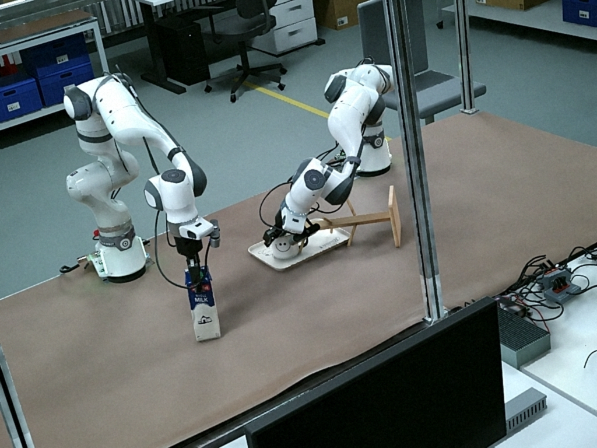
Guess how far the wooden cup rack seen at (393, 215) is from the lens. 320 centimetres
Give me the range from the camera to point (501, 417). 214 centimetres
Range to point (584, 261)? 303 centimetres
